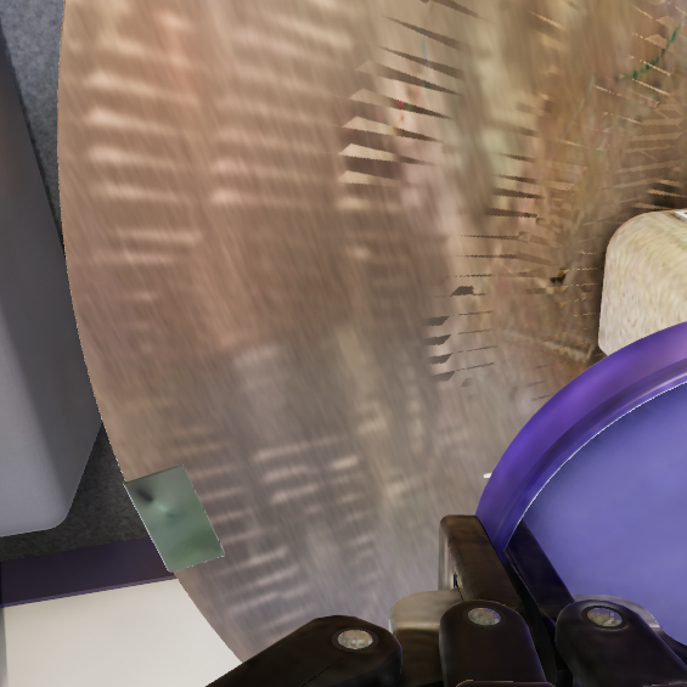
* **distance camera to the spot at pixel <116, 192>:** 33.6 cm
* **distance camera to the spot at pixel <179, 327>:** 35.8 cm
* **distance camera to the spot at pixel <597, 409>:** 14.2 cm
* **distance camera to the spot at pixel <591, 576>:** 17.0 cm
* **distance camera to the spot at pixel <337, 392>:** 37.4 cm
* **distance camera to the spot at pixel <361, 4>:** 31.9 cm
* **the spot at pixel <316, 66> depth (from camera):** 32.6 cm
